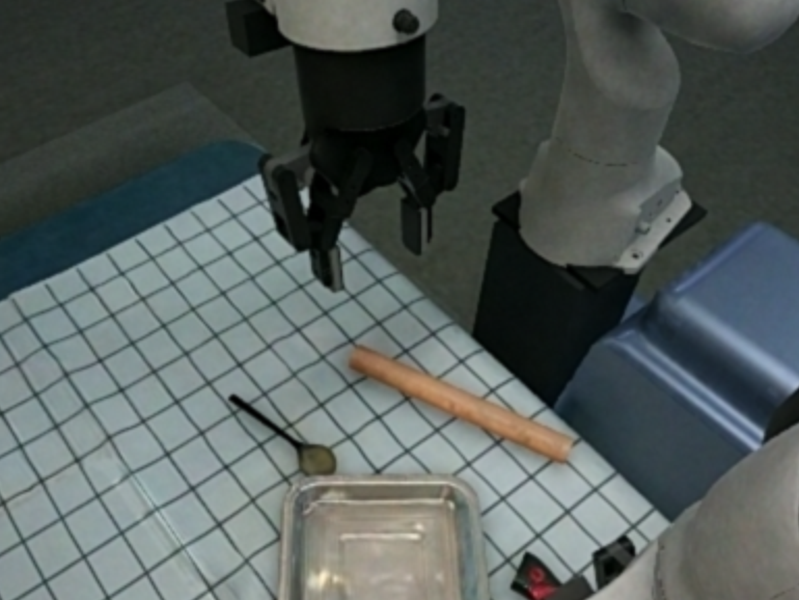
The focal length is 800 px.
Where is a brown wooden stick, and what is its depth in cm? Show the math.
Position in the image: (451, 399)
Opposite edges: (352, 354), (568, 451)
Size in pixels = √((568 - 352)² + (451 - 354)²) = 237 px
True size ≈ 23.4 cm
Depth = focal length × true size / size in pixels = 800 × 23.4 / 237 = 79.0 cm
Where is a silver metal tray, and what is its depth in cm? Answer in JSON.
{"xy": [399, 563], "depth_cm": 70.9}
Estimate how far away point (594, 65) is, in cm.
75.0
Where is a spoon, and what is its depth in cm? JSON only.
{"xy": [314, 457], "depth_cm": 75.5}
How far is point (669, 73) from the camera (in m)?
0.76
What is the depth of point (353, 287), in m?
0.90
